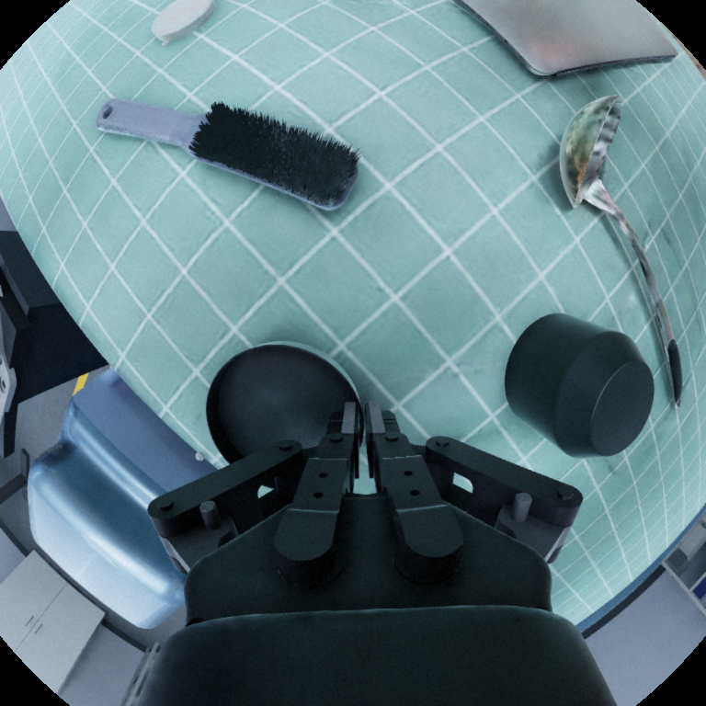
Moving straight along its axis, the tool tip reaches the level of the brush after 0.8 cm.
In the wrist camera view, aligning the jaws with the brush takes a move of 6.4 cm to the left and 13.8 cm up.
